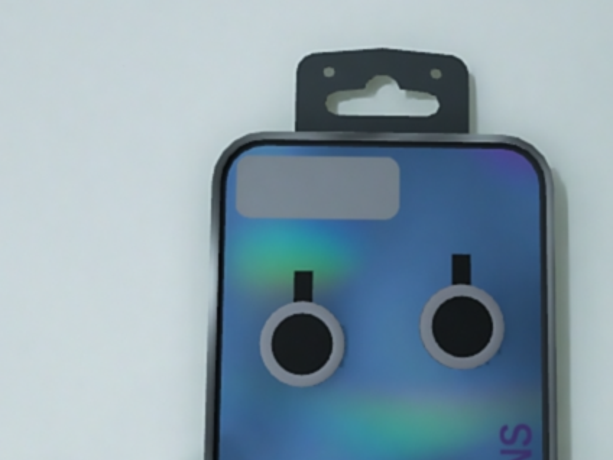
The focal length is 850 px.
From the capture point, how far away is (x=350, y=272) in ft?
0.444

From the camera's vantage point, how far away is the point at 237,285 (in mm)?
136

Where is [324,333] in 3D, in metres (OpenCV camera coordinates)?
(0.003, 0.016, 0.133)

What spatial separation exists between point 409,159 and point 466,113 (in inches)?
0.54

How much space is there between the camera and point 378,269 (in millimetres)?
135

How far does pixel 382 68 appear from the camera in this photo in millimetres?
143

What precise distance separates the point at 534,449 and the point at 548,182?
0.137 ft

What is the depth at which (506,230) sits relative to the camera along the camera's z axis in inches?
5.33

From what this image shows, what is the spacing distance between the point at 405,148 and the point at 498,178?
0.051ft

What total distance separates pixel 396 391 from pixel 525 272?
2.8 centimetres

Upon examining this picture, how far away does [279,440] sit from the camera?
0.133m

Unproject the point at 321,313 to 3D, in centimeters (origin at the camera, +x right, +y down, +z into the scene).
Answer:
(0.2, 1.3, 13.3)

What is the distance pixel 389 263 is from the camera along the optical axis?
5.33 inches

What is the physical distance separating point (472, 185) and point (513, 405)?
0.116 feet

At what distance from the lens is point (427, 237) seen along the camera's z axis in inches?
5.34

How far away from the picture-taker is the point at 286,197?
0.137 metres

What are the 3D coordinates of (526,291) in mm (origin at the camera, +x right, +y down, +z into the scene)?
(35, 10, 134)

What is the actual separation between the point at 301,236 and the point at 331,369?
0.022 meters
